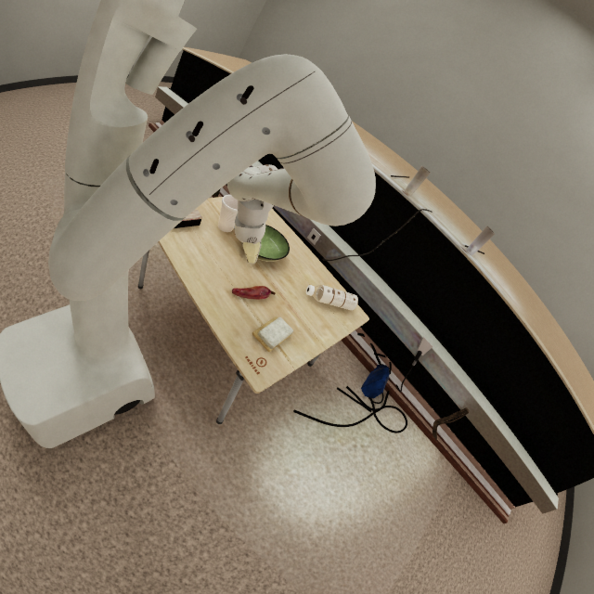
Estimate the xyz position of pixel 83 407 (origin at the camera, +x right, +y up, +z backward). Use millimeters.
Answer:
(-617, -321, -674)

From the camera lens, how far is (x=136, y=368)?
0.822 m

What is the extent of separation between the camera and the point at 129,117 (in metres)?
0.353

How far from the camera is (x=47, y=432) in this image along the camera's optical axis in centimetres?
60.0

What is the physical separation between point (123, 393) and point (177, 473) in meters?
0.369

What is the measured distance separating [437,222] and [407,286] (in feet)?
1.234

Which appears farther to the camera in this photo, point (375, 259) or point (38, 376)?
point (375, 259)

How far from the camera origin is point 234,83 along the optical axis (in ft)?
0.798

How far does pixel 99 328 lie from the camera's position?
0.642 m

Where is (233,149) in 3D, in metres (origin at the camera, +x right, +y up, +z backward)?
(-0.065, 0.151, -0.278)

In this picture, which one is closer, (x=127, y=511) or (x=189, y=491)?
(x=127, y=511)

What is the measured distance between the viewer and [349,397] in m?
1.461

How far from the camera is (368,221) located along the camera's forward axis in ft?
4.875

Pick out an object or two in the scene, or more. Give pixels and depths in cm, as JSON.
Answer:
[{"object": "dark red pepper", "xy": [264, 291], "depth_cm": 98.0}, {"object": "small kitchen sponge", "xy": [281, 332], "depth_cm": 90.9}, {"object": "white plastic bottle", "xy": [348, 300], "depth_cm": 111.3}]

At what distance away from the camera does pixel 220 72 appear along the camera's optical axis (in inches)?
68.14

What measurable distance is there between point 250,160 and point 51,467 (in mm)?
1148

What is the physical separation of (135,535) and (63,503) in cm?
27.0

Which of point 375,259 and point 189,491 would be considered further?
point 375,259
